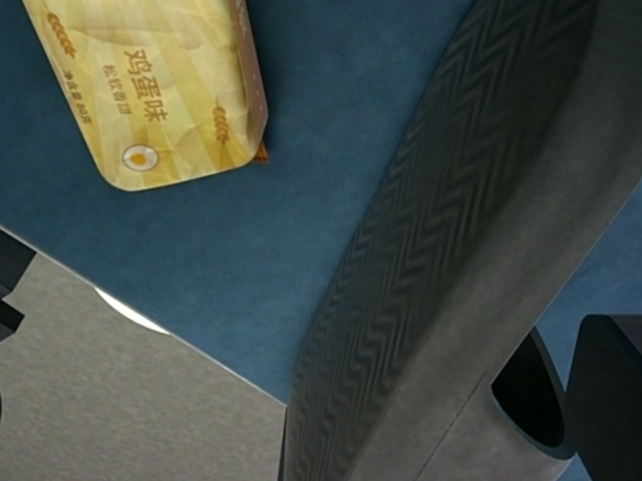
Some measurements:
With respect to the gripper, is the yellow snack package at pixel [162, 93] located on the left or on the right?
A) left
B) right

A

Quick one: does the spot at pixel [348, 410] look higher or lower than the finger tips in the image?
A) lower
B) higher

A

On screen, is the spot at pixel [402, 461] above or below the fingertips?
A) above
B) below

B

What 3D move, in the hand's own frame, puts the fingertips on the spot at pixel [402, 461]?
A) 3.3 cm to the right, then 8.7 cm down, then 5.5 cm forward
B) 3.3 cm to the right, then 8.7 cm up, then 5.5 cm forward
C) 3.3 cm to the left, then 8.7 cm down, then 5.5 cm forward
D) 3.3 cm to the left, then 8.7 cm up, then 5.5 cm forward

A

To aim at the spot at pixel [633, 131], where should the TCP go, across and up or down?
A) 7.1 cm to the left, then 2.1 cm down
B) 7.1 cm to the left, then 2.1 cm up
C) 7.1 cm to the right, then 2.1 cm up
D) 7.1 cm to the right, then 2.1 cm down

C

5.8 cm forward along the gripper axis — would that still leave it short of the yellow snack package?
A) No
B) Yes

B

